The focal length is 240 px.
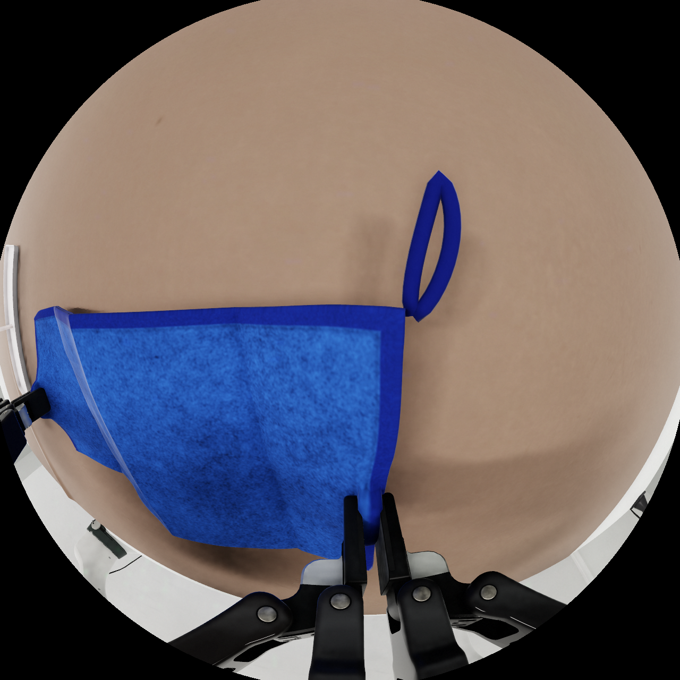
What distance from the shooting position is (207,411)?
0.296ft

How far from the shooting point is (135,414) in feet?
0.255

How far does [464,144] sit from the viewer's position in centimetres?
7.1

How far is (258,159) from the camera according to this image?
0.078 metres

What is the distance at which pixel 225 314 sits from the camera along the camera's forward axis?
86mm

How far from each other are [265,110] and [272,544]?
232mm

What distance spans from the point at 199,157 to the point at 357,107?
0.076m

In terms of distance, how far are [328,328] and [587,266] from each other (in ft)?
0.491

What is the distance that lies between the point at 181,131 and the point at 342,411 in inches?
6.15

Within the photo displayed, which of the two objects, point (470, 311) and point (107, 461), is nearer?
point (470, 311)

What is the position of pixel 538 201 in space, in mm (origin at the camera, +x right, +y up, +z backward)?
(97, 68, -75)

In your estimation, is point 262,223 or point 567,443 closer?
point 262,223

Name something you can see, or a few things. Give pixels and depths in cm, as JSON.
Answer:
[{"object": "blue towel", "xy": [218, 423], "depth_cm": 9.3}]

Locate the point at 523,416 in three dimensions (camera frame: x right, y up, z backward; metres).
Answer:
(0.102, -0.043, -0.103)

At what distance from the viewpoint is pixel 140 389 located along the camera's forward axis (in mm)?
77

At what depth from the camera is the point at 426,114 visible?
68mm

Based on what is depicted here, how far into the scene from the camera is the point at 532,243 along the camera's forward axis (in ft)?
0.265
